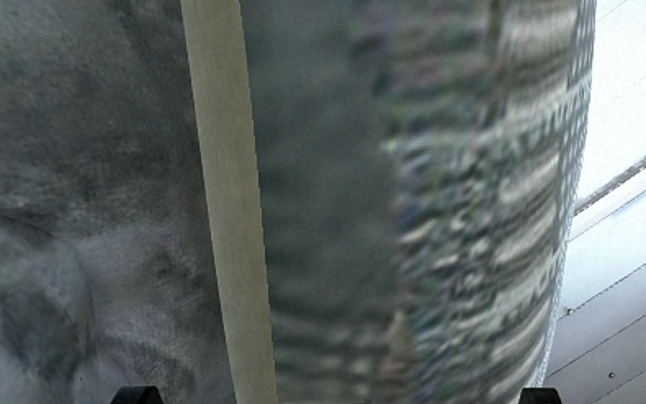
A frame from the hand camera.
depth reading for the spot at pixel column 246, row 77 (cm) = 6.5
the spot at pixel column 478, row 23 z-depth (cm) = 6.6
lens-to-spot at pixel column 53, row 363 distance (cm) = 12.1
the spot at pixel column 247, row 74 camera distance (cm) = 6.4
